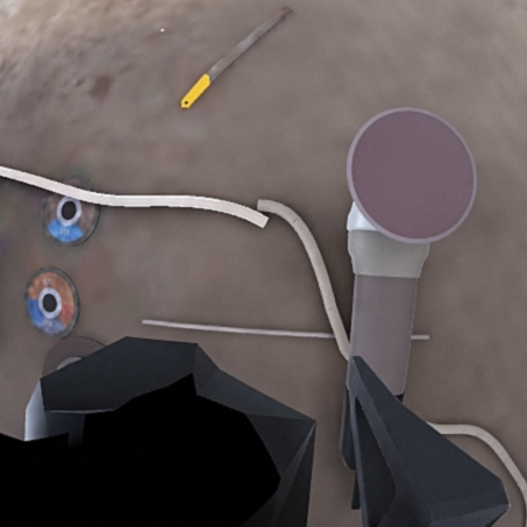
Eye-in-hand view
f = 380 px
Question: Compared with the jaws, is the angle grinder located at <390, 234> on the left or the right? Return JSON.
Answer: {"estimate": "right"}

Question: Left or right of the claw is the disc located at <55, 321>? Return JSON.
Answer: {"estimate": "left"}

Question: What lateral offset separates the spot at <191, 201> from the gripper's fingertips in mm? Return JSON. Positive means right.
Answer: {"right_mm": -73}

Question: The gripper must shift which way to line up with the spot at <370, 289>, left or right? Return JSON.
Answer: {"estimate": "right"}

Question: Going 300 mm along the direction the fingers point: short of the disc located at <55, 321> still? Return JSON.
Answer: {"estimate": false}

